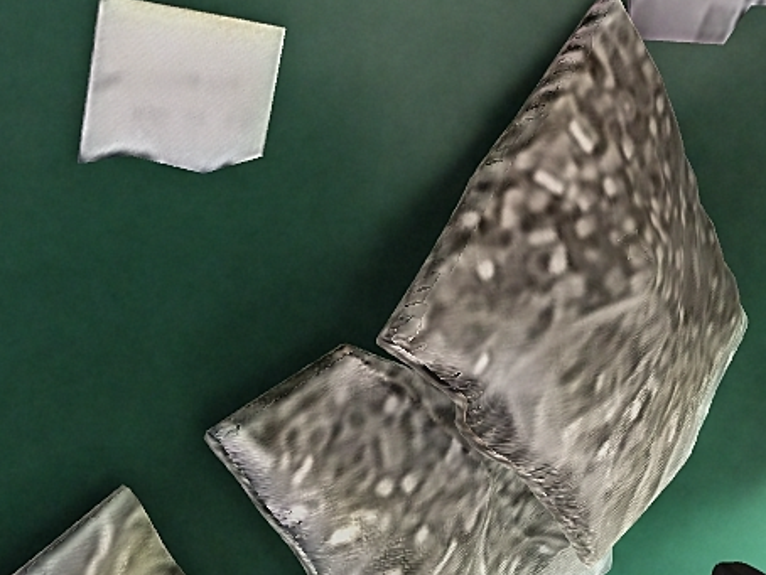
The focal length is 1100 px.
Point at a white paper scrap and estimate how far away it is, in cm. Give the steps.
Position in the image: (167, 53)
Endpoints: (172, 164), (192, 10)
Size in pixels = sqrt((192 - 172)**2 + (164 - 10)**2) = 155 px
True size ~ 4.5 cm
Depth = focal length * true size / size in pixels = 1100 * 4.5 / 155 = 31.9 cm
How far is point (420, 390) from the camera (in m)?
0.396
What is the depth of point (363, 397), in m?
0.391
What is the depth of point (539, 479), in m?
0.414
